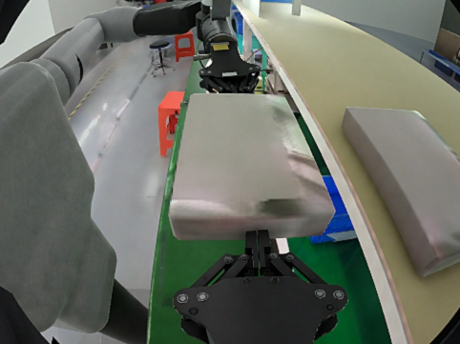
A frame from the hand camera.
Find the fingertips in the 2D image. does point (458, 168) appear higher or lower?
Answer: In the 2D image, point (458, 168) appears higher than the fingertips.
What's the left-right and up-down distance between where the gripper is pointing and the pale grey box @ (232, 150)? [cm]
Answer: Adjust 2.0 centimetres to the left and 4.5 centimetres up.
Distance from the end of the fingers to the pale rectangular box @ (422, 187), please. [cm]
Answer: Around 14.6 centimetres, I'd say.
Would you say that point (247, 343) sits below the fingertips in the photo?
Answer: Yes.
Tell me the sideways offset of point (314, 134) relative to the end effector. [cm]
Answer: 7.9 centimetres to the right, approximately.
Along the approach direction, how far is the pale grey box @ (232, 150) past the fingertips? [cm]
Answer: About 5.7 centimetres along the axis.
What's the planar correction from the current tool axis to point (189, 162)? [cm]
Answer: To line the gripper up with point (189, 162) in its own frame, it should move 5.4 centimetres to the left and 4.1 centimetres up.
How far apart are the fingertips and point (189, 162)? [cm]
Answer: approx 7.8 centimetres
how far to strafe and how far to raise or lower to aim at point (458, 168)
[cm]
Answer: Translate 21.5 centimetres to the right and 4.2 centimetres up.
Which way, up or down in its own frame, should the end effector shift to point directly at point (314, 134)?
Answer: To aim directly at point (314, 134), the end effector must shift, in its own frame, up.
